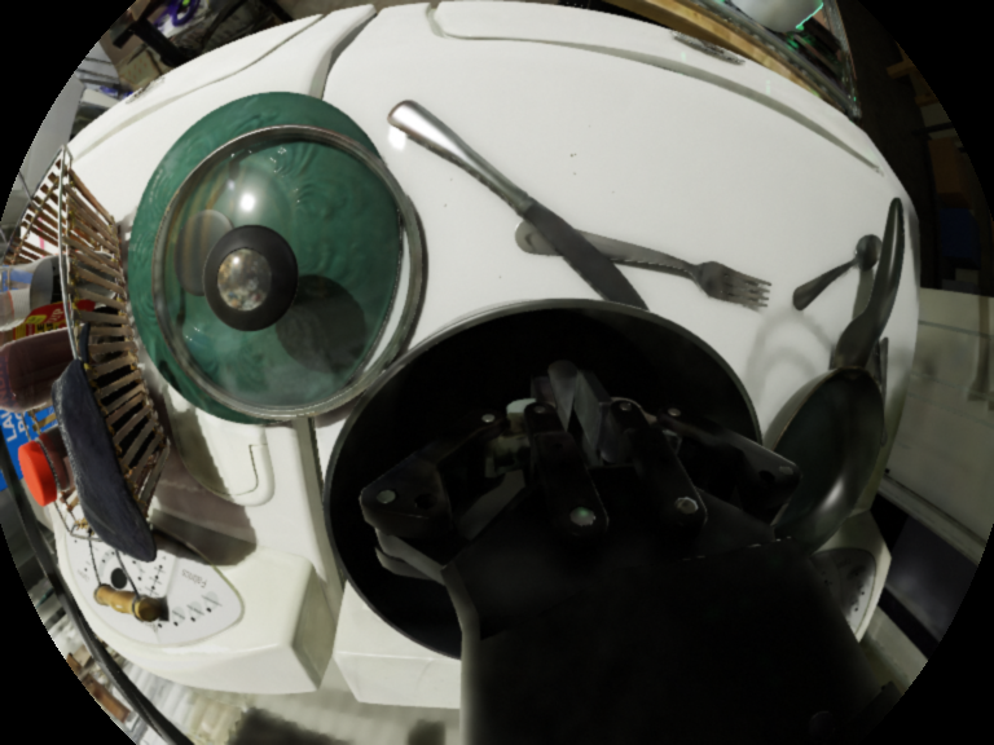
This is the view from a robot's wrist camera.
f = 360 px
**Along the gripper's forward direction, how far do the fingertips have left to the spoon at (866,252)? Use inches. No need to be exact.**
Roughly 3 inches.

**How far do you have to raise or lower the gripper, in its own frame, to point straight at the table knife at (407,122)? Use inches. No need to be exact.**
It's 6 inches up.

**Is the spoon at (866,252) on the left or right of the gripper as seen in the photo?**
It's right for the spoon at (866,252).

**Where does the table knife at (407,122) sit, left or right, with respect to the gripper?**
Looks like left.

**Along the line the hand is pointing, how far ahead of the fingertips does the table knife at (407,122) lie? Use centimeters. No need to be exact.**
8 centimeters forward.

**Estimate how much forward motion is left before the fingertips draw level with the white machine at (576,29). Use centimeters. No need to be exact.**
Still 14 centimeters.

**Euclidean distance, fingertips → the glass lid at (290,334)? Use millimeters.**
The gap is 149 millimeters.

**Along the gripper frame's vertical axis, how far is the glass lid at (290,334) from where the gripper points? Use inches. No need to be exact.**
Move 1 inch up.

